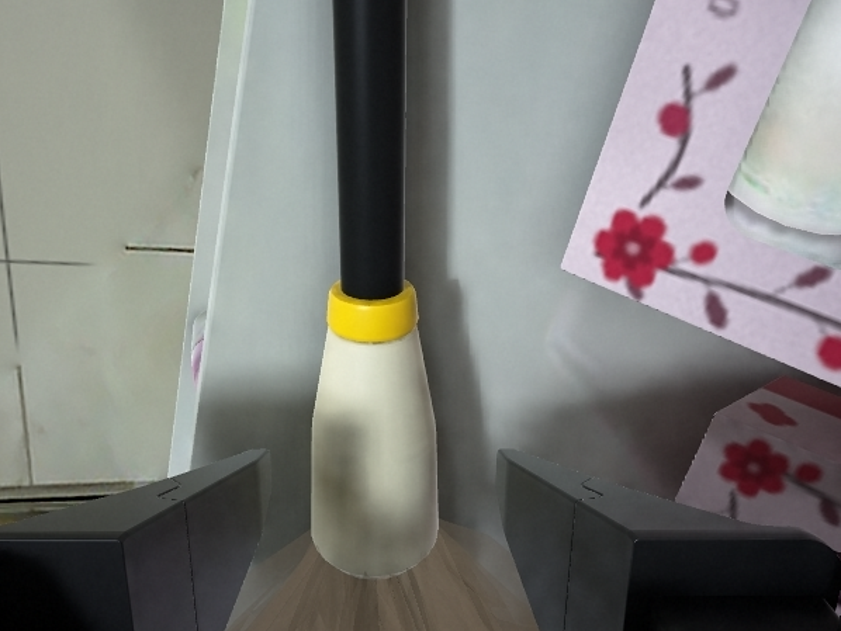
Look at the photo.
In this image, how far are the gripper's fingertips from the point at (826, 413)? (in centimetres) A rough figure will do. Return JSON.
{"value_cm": 12}
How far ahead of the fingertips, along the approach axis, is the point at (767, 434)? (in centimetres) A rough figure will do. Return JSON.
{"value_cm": 1}
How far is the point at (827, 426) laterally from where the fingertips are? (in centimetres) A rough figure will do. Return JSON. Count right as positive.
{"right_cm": 12}
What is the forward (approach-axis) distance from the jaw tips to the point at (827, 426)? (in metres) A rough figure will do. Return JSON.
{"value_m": 0.02}
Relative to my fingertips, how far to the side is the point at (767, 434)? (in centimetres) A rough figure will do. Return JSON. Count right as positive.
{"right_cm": 10}
